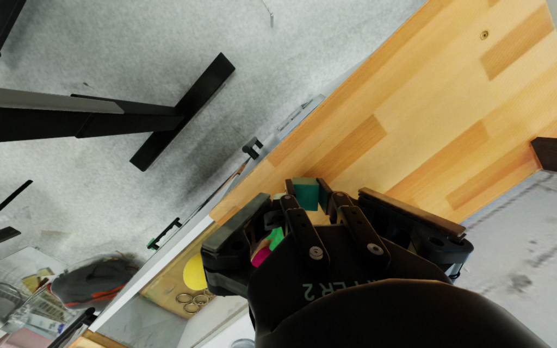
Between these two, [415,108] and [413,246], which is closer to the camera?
[413,246]

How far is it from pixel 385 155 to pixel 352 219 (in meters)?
0.14

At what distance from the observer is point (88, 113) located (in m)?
0.31

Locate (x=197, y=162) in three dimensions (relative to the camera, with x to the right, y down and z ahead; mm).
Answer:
(-377, -55, 767)

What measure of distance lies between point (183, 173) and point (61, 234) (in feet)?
2.47

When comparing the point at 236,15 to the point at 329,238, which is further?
the point at 236,15

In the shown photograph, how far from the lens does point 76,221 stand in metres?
0.84

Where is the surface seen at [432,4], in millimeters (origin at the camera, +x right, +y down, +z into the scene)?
(142, -156, 152)

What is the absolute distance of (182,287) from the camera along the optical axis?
0.36m

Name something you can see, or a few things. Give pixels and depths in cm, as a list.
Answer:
- metal rings [185,310]: 38.3 cm

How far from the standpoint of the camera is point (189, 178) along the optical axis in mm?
789

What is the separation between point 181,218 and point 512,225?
1.03 m

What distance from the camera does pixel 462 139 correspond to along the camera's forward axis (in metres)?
0.19

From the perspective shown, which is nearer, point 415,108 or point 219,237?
point 219,237

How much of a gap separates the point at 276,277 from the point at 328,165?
0.15 meters

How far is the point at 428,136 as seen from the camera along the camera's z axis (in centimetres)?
18.7

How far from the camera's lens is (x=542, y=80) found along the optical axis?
173 mm

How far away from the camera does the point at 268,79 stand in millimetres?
674
